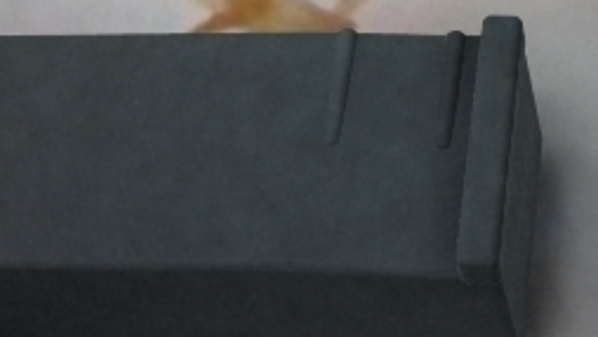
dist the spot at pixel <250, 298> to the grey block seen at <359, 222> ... 0.028m
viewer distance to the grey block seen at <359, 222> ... 0.391m
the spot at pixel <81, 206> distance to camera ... 0.406m
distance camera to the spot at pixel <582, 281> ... 0.421m
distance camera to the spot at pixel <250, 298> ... 0.401m
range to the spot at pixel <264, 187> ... 0.399m
